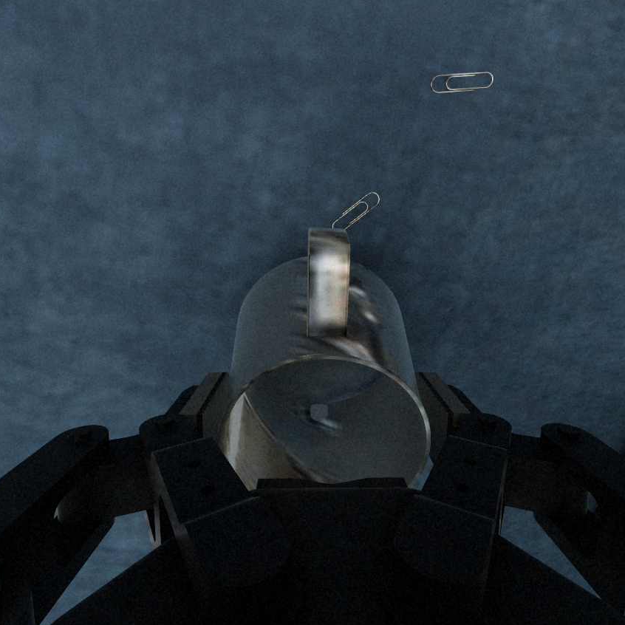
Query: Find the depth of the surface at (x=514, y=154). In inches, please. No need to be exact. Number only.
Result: 7
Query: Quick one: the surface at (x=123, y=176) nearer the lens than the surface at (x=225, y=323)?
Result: yes
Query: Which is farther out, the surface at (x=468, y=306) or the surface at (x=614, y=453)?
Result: surface at (x=468, y=306)
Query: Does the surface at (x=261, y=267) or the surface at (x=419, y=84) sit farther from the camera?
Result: surface at (x=261, y=267)
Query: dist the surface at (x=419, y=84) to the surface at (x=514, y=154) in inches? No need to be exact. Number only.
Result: 2
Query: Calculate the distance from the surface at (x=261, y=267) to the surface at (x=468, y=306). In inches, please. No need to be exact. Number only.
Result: 5
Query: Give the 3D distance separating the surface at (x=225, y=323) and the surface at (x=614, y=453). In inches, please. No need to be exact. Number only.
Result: 7
